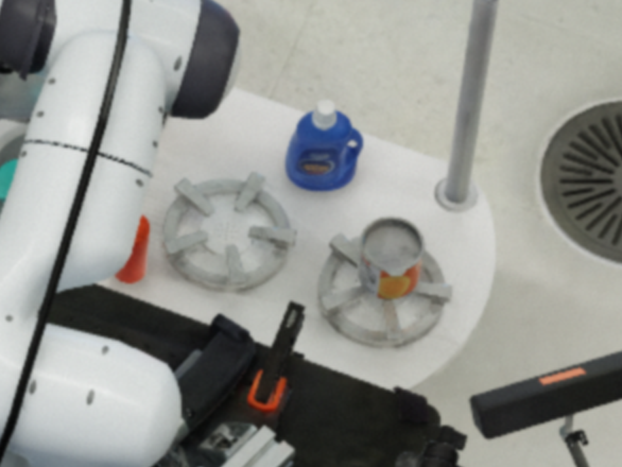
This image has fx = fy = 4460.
Looking through the camera, the blue bottle at (312,169) is about 4.58m away.
Looking through the camera, the labelled can at (397,290) is about 4.51m away.
The camera sees the spot at pixel (182,59) at a depth of 3.75m.
